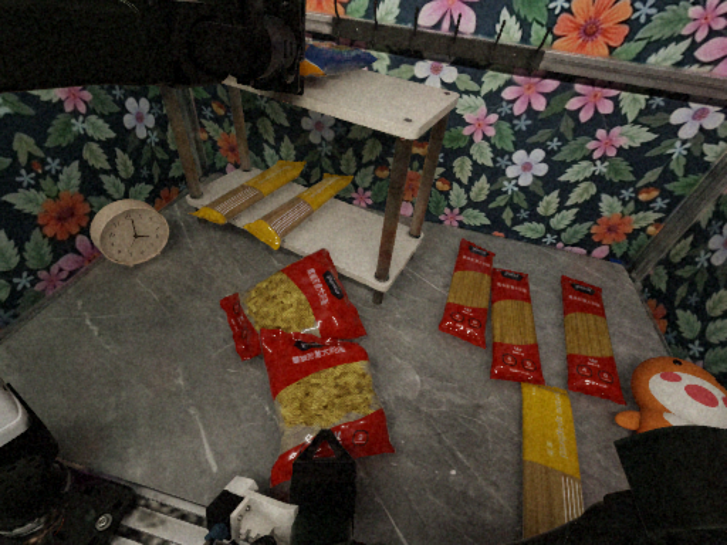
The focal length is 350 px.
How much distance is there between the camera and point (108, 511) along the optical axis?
0.383 metres

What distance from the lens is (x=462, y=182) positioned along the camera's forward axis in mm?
859

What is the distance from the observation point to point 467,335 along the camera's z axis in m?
0.633

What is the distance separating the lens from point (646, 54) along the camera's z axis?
2.039 ft

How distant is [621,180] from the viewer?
30.32 inches

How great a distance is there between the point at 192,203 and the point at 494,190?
707mm

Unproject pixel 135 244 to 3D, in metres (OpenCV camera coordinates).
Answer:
(-0.441, -0.054, 0.673)

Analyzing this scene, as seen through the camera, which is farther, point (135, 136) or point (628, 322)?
point (135, 136)

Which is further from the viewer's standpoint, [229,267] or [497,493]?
[229,267]

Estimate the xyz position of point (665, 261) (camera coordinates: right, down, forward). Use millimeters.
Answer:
(707, -25, 814)

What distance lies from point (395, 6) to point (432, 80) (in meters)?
0.150

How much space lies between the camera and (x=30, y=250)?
63.3 centimetres

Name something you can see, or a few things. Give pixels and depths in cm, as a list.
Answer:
- round cream clock (129,234): 65.5 cm
- red spaghetti pack (592,352): 61.8 cm
- red pasta bag (324,399): 48.9 cm
- yellow spaghetti bag (545,430): 51.2 cm

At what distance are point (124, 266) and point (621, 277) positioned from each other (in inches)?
43.13

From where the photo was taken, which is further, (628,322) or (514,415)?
(628,322)

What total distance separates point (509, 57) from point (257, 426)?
0.759 m

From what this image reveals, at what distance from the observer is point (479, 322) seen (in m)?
0.647

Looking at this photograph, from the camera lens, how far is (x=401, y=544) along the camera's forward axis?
1.353 feet
